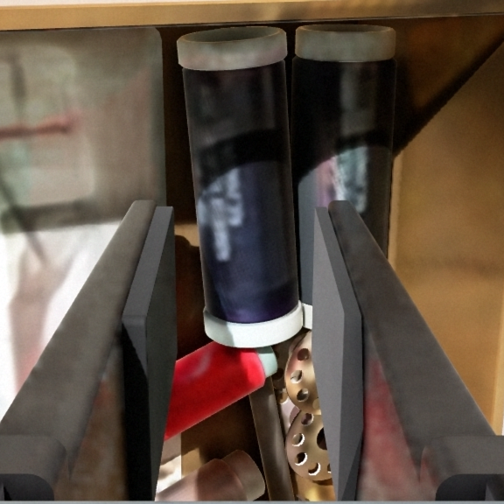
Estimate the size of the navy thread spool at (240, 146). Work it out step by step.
True size ≈ 6.0 cm
Opposite edges: (230, 28), (259, 347)
Size in the image = √((259 − 230)² + (347 − 28)²) = 320 px
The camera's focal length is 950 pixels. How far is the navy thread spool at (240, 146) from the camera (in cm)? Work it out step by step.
Distance = focal length × true size / size in the image = 950 × 6.0 / 320 = 17.8 cm
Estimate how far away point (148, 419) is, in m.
0.120
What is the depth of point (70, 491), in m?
0.081
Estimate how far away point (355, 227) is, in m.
0.149
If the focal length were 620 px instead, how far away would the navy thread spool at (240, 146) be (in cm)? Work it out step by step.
Distance = focal length × true size / size in the image = 620 × 6.0 / 320 = 11.6 cm
